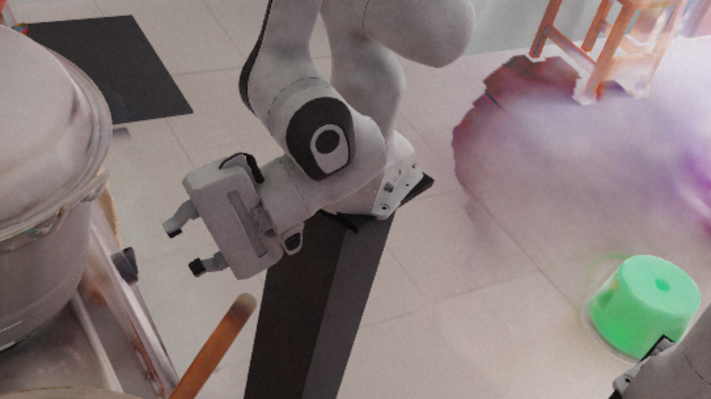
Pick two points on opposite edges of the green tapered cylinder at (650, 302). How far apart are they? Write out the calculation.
Real size: about 29.5 cm
Opposite edges: (608, 350), (681, 269)
Apparent size = sqrt((681 - 608)^2 + (350 - 269)^2) = 109 px
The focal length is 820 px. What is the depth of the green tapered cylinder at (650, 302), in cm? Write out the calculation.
Distance from the camera = focal length * real size / apparent size = 820 * 29.5 / 109 = 221.9 cm
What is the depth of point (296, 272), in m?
1.424
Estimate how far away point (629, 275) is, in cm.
216.6
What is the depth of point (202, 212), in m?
0.991
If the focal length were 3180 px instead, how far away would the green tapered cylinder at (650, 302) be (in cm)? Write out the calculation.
Distance from the camera = focal length * real size / apparent size = 3180 * 29.5 / 109 = 860.6 cm
